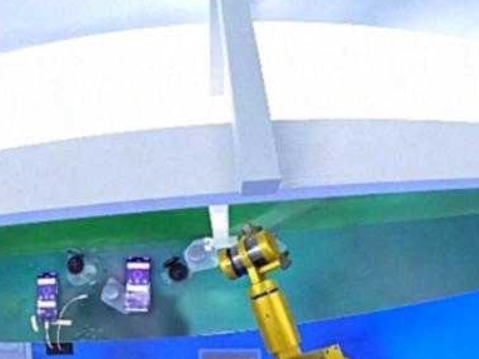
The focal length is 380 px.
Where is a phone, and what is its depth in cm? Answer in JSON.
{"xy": [140, 273], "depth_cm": 111.4}
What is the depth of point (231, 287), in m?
1.131
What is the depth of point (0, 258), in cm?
110.0
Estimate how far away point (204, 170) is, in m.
0.320
